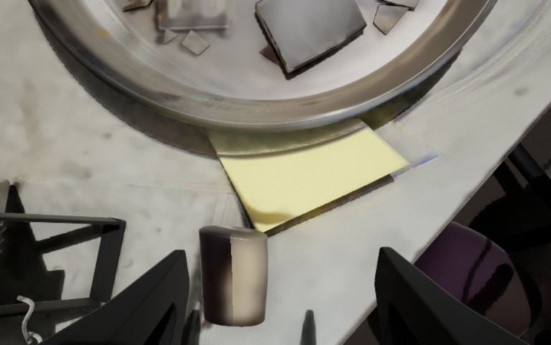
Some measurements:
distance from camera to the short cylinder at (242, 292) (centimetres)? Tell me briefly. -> Seen from the camera, the short cylinder at (242, 292) lies at a depth of 18.1 cm.
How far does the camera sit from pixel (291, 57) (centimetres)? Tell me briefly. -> The estimated depth of pixel (291, 57) from the camera is 19.5 cm.
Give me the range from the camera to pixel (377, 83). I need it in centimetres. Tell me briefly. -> Seen from the camera, pixel (377, 83) lies at a depth of 19.2 cm.
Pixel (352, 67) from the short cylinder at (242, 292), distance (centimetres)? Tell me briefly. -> The short cylinder at (242, 292) lies at a distance from pixel (352, 67) of about 12.0 cm.
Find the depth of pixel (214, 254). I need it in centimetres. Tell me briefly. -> Seen from the camera, pixel (214, 254) lies at a depth of 18.1 cm.
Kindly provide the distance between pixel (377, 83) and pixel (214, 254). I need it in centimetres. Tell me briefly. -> The distance separating pixel (377, 83) and pixel (214, 254) is roughly 10.9 cm.
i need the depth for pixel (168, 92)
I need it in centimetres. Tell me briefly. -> From the viewpoint of this photo, pixel (168, 92) is 19.3 cm away.
